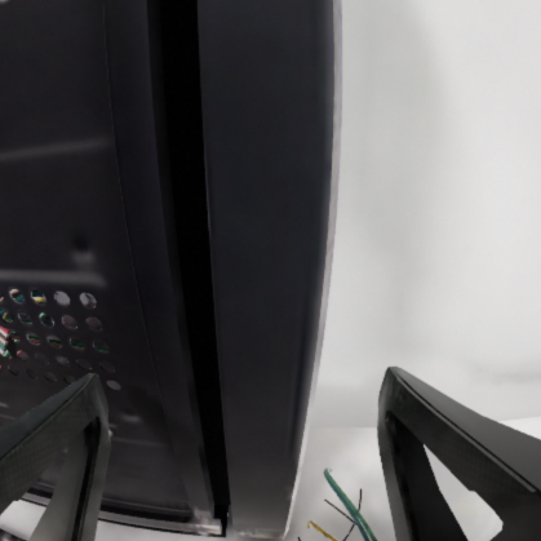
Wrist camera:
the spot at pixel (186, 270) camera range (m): 0.10
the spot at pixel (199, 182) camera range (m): 0.08
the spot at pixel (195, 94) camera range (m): 0.07
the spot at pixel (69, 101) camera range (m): 0.06
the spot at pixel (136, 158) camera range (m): 0.07
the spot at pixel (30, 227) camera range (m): 0.08
